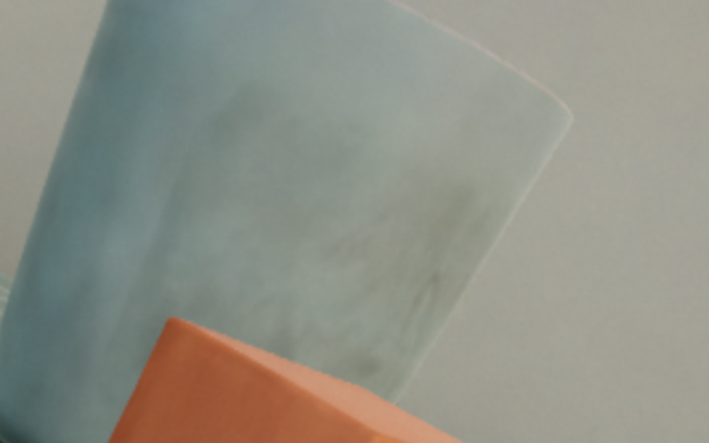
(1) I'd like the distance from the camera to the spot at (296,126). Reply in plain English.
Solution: Estimated at 23.3 cm.
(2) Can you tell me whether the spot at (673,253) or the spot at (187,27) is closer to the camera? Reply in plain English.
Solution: I'd say the spot at (187,27).
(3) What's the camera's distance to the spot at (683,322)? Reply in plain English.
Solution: It's about 39.2 cm away.
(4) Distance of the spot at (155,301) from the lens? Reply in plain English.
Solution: The spot at (155,301) sits about 23.7 cm away.
